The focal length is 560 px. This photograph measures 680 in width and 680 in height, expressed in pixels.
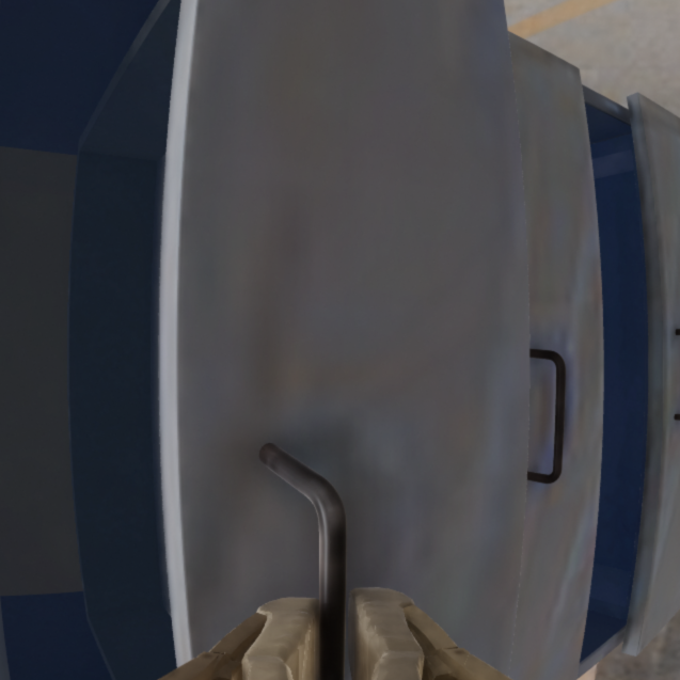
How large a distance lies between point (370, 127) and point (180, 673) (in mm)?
166

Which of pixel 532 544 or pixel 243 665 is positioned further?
pixel 532 544

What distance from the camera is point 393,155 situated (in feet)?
0.607

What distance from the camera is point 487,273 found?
0.697ft

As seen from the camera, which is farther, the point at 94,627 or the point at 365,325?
the point at 94,627

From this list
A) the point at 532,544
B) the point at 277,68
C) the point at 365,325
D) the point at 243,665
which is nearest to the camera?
the point at 243,665

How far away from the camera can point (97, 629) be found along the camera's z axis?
1.737ft

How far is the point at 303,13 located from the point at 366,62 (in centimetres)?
2.9

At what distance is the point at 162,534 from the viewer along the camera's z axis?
1.908 feet

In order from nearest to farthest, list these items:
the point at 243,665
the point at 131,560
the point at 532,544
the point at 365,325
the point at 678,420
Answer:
the point at 243,665 → the point at 365,325 → the point at 532,544 → the point at 678,420 → the point at 131,560

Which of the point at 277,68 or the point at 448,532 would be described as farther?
the point at 448,532

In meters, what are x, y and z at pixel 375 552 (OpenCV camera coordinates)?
(0.012, 0.073, 0.185)

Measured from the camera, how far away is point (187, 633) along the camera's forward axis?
15.0cm

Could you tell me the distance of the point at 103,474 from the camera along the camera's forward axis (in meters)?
0.567

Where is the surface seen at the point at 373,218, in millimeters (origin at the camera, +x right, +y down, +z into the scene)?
(11, -40, 181)

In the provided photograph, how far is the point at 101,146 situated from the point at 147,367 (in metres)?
0.242

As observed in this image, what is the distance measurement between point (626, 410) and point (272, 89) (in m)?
0.649

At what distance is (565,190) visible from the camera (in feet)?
1.381

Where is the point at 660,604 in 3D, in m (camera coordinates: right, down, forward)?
(0.361, 0.323, 0.537)

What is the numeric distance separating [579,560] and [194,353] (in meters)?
0.435

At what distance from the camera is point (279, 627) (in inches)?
4.59

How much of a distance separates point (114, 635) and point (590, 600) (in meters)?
0.536

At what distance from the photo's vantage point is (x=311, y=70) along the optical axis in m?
0.166
